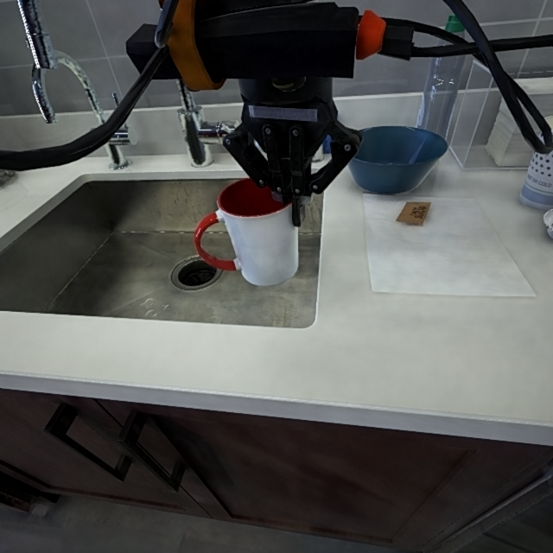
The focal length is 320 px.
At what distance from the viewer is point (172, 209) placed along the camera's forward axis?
78.4 cm

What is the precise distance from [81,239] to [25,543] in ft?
3.08

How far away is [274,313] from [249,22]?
48.4 cm

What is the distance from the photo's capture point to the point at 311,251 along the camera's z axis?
2.391ft

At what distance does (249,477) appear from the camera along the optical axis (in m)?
0.57

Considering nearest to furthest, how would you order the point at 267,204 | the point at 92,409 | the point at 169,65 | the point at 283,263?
1. the point at 169,65
2. the point at 283,263
3. the point at 267,204
4. the point at 92,409

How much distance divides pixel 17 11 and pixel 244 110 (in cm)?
71.5

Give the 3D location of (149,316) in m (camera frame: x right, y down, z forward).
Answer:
(-0.248, 0.079, 0.628)

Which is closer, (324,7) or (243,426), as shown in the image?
(324,7)

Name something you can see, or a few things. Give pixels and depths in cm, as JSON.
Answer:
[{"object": "dish soap bottle", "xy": [434, 119], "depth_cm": 56.2}, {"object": "white rectangular sheet", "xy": [442, 240], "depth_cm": 44.8}, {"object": "large chrome faucet", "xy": [46, 52], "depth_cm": 46.5}, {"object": "blue bowl", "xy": [411, 154], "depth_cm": 60.3}, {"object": "sugar packet", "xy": [408, 213], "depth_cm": 49.8}]

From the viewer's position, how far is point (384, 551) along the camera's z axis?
865mm

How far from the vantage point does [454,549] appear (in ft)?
1.98

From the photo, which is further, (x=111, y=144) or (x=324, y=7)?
(x=111, y=144)

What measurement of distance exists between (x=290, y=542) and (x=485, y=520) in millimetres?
614

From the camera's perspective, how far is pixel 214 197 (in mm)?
744

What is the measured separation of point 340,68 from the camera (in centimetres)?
15.5

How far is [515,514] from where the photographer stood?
418 millimetres

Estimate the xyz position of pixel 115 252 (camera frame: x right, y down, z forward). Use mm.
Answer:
(-397, -59, 792)
